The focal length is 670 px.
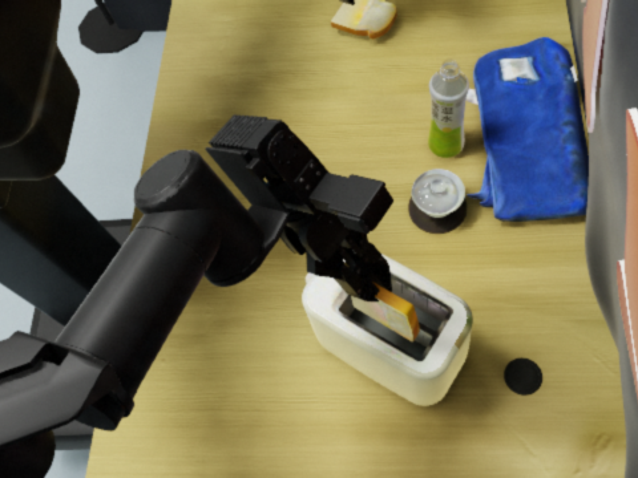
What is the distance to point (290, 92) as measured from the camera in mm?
1310

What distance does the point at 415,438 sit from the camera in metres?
0.991

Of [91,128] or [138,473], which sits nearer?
[138,473]

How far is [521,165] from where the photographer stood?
1.130 meters

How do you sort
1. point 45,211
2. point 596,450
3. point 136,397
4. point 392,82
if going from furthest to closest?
1. point 392,82
2. point 45,211
3. point 136,397
4. point 596,450

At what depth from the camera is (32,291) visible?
1.328 metres

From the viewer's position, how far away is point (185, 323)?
3.693 feet

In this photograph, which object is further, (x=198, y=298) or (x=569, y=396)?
(x=198, y=298)

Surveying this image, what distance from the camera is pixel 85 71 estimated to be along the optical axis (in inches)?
95.18

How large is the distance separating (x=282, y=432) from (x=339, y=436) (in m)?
0.087

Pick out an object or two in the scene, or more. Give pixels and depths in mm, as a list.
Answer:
- bread slice [382, 311]: 831 mm
- white teacup lid [428, 191]: 1093 mm
- blue towel [527, 182]: 1108 mm
- water bottle [451, 105]: 1058 mm

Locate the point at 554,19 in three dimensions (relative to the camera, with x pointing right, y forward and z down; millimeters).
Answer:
(463, 1302, -432)

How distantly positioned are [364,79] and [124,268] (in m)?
0.845

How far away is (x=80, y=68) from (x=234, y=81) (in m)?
1.313

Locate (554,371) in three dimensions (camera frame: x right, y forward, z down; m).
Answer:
(0.357, 1.005, 0.200)

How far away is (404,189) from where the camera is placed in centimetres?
118.0

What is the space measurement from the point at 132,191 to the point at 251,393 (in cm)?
126.8

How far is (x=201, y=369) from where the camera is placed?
3.563 feet
